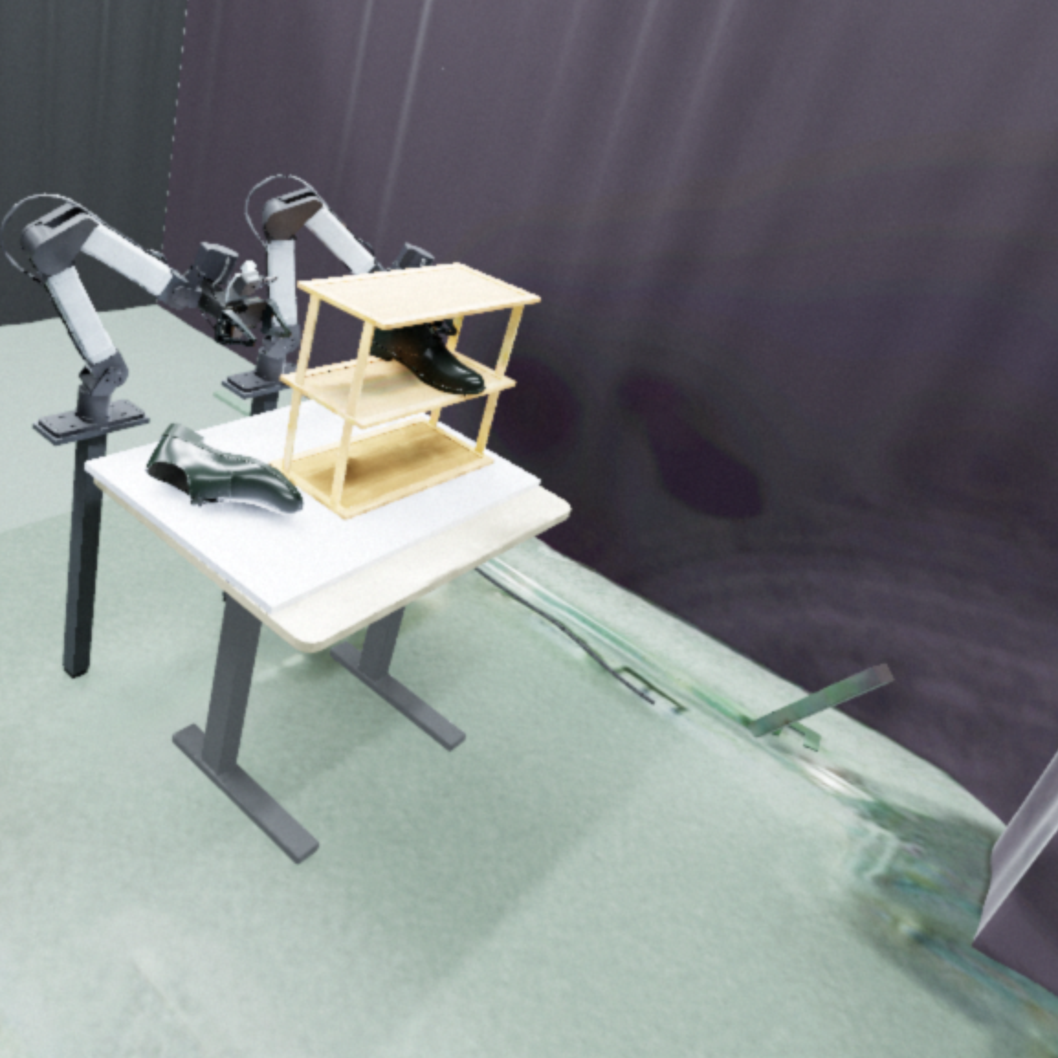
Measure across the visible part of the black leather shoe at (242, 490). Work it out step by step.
True size ~ 27.2 cm
Edges: (154, 450), (293, 513)
Apparent size = sqrt((293 - 154)**2 + (513 - 450)**2) = 153 px
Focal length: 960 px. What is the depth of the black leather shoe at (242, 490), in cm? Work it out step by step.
Depth = focal length * true size / apparent size = 960 * 27.2 / 153 = 170.7 cm
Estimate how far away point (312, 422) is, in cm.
210.5
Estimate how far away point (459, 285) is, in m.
1.934
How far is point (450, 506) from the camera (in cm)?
191.1
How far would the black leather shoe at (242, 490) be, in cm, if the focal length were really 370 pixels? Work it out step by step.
Depth = focal length * true size / apparent size = 370 * 27.2 / 153 = 65.8 cm
